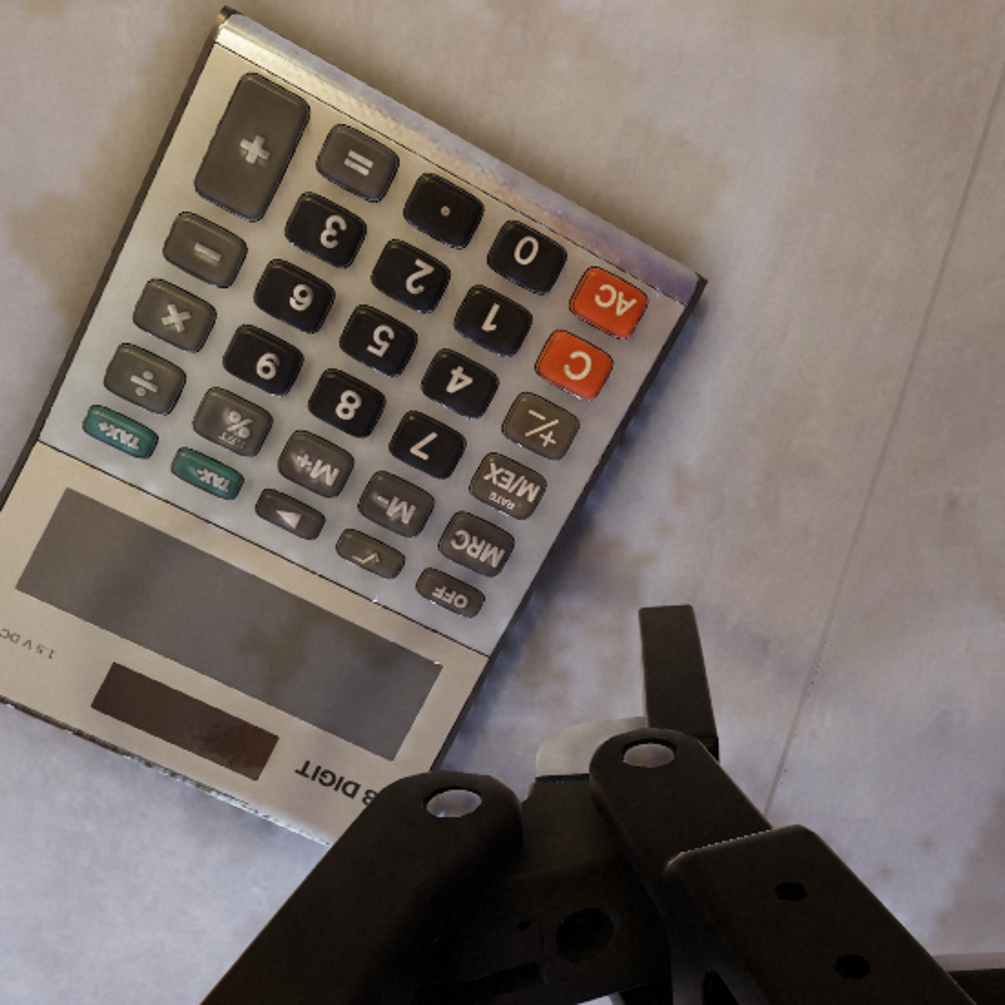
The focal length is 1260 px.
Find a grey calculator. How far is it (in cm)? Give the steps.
Location: (376, 531)
Edges: (152, 769), (467, 140)
Span in pixels = sqrt((467 - 152)^2 + (769 - 140)^2) = 703 px
True span ≈ 13.9 cm
Distance = focal length * true span / span in pixels = 1260 * 13.9 / 703 = 24.9 cm
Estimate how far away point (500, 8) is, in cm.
23.8
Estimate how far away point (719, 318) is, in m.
0.259
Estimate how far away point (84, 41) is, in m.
0.237
